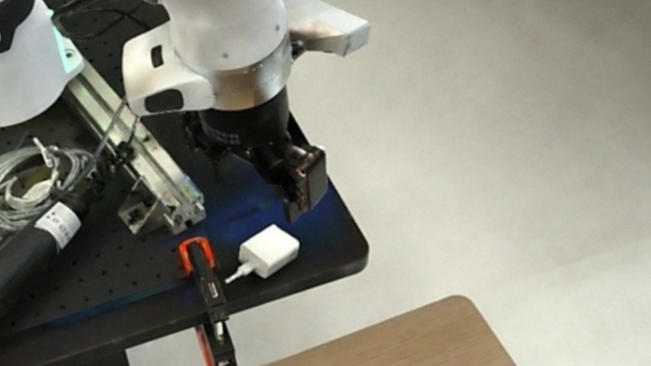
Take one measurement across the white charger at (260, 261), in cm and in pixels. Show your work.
True span ≈ 4.1 cm
Opposite edges: (247, 240), (269, 274)
Apparent span = √((269 - 247)² + (274 - 240)²) = 40 px
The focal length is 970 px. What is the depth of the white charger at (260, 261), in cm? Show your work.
Distance = focal length · true span / apparent span = 970 · 4.1 / 40 = 99.4 cm
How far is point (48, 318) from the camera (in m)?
0.957
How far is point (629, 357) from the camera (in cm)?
174.0
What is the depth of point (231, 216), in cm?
104.2
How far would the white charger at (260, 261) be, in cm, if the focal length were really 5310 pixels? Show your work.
Distance = focal length · true span / apparent span = 5310 · 4.1 / 40 = 544.3 cm
